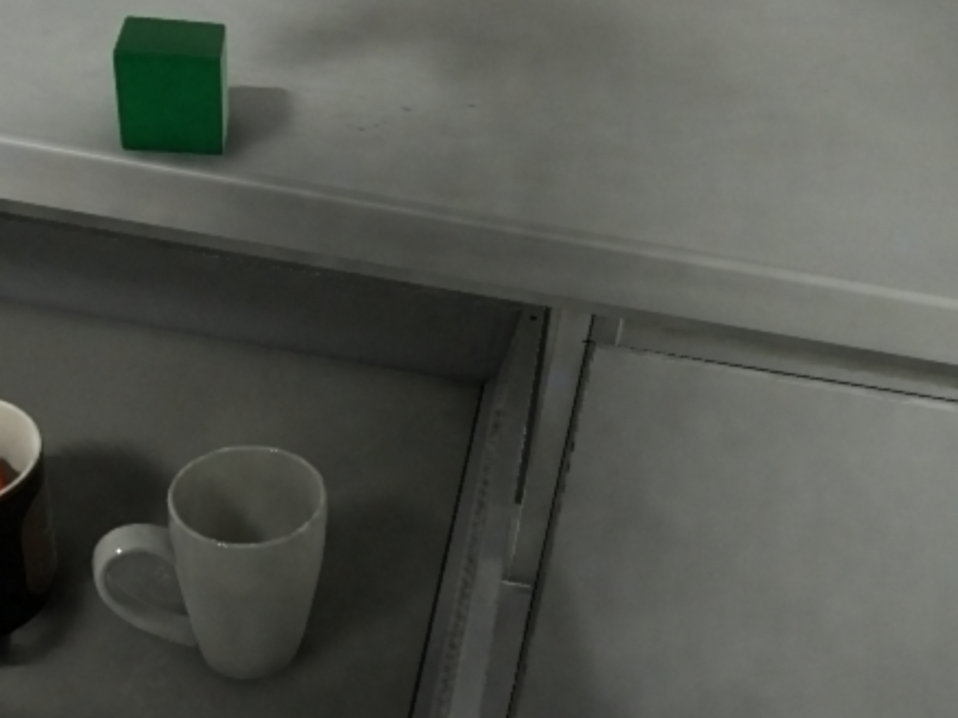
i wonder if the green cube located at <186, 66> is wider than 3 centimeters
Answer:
yes
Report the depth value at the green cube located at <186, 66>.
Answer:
approx. 52.2 centimeters
